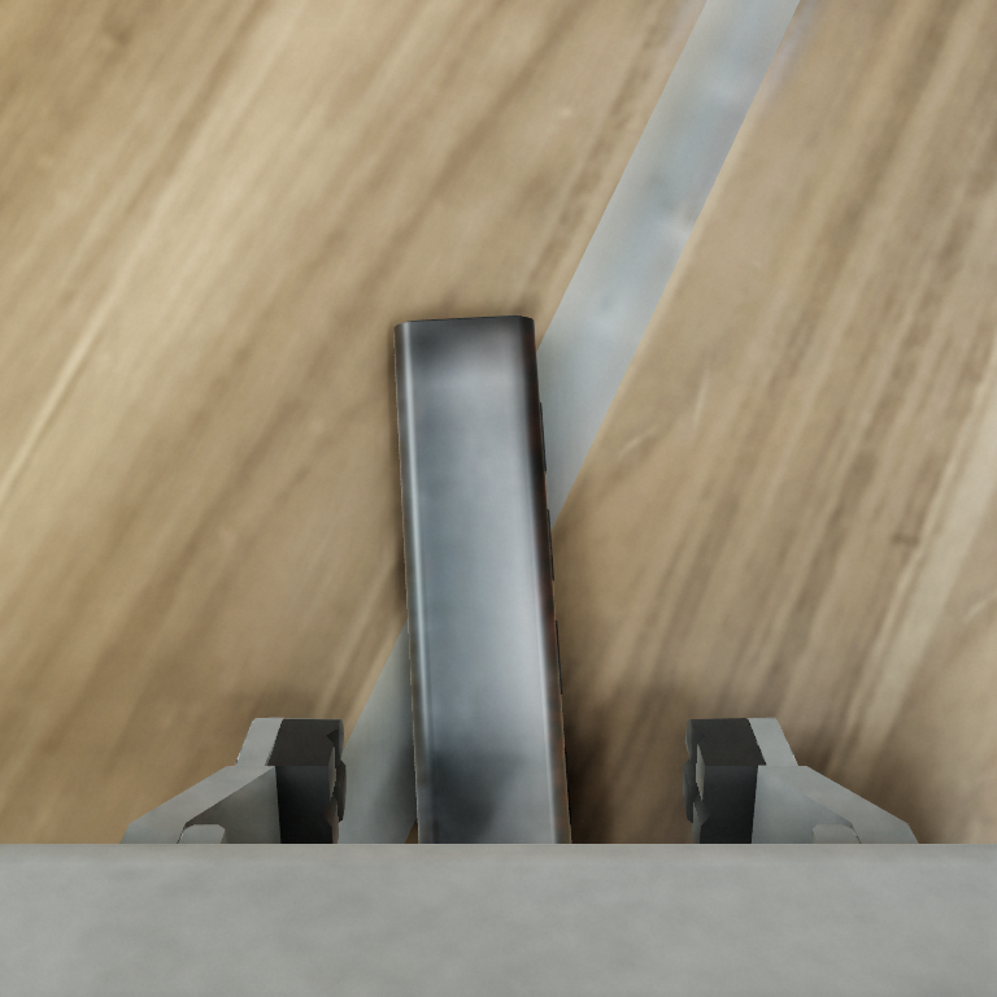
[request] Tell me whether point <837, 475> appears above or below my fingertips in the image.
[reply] above
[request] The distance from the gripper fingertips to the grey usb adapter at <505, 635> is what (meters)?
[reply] 0.022 m
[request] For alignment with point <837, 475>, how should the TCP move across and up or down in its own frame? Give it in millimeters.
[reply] 65 mm right, 34 mm up
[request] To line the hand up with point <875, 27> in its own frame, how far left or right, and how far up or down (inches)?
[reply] 3.1 in right, 4.7 in up
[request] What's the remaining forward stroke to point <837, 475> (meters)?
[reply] 0.046 m
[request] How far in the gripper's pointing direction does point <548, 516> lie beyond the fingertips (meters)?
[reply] 0.032 m
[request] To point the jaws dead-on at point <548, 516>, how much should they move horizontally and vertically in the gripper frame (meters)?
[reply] 0.007 m right, 0.031 m up
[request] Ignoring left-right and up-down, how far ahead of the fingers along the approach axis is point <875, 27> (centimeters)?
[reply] 9.4 cm
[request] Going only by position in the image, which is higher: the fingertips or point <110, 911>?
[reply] the fingertips
